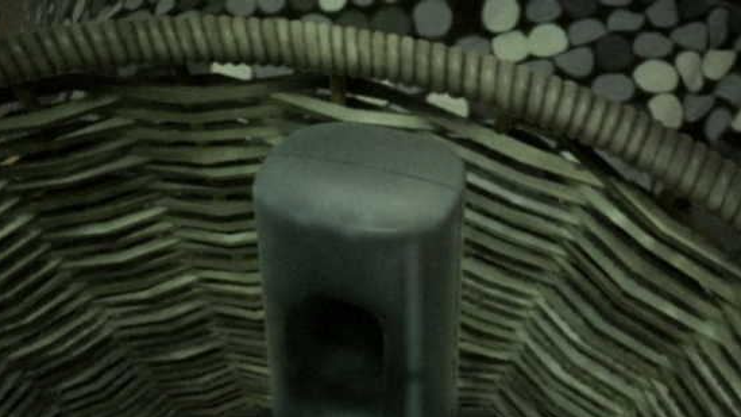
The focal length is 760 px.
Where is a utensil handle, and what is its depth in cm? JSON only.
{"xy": [336, 221], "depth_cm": 6.5}
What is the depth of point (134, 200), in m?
0.18
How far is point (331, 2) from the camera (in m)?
0.56
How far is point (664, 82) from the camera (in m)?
0.52
